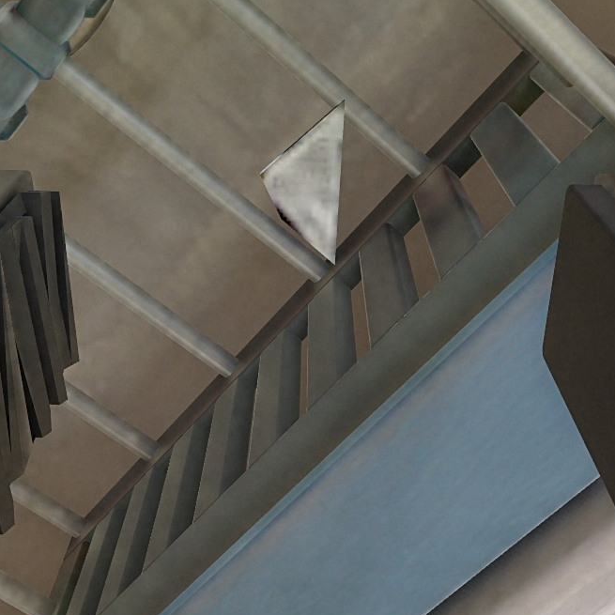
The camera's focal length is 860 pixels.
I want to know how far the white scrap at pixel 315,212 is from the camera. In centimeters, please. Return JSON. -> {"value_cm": 20.5}
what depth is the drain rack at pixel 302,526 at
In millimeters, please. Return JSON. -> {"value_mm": 148}
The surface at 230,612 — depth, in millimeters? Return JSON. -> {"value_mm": 157}
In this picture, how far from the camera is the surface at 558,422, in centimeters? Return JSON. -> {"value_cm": 13.8}
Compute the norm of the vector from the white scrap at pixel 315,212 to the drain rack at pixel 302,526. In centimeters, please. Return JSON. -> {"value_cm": 8.3}
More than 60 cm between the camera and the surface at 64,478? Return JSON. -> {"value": false}
